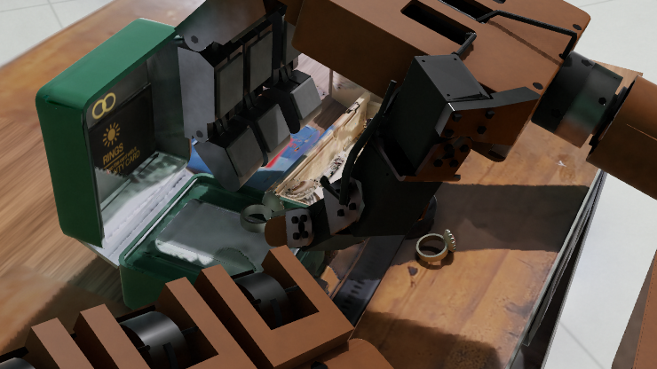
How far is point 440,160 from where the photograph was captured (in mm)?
376

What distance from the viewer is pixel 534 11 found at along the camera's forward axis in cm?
45.4

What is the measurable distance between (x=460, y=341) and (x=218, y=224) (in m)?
0.16

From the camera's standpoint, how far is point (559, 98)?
0.42 meters

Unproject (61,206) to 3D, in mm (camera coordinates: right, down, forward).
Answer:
(-151, 12, 483)

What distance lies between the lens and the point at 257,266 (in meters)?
0.50

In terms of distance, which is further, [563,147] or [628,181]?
[563,147]

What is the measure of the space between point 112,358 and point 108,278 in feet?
1.19

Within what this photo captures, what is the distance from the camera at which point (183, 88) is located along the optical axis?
49.2 centimetres

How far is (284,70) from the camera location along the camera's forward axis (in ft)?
1.85

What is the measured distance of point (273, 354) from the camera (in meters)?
0.21

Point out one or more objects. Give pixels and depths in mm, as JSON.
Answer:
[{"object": "black warranty card", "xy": [129, 144], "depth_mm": 533}]

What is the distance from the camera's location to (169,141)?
56.1 centimetres

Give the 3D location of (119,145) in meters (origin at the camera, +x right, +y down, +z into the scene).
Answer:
(-0.128, -0.024, 0.523)

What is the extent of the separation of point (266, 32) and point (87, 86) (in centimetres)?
12.5

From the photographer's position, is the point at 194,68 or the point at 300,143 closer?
the point at 194,68

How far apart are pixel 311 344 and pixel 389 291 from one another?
0.33m

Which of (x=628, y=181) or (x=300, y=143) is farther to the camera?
(x=300, y=143)
